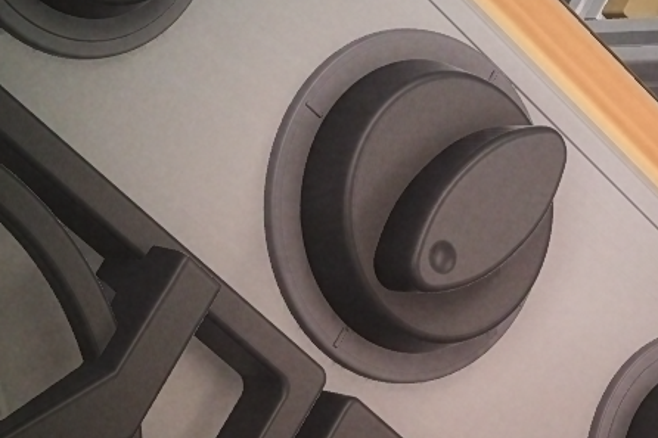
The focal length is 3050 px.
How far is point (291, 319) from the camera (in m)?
0.487
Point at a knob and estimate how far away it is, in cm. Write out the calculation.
Pixel: (446, 251)
Opposite edges: (379, 346), (470, 73)
Size in the image = sqrt((470 - 379)**2 + (346 - 73)**2) = 288 px
True size ~ 4.7 cm
Depth = focal length * true size / size in the image = 3050 * 4.7 / 288 = 49.8 cm
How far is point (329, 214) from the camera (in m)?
0.481
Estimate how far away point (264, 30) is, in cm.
48.3
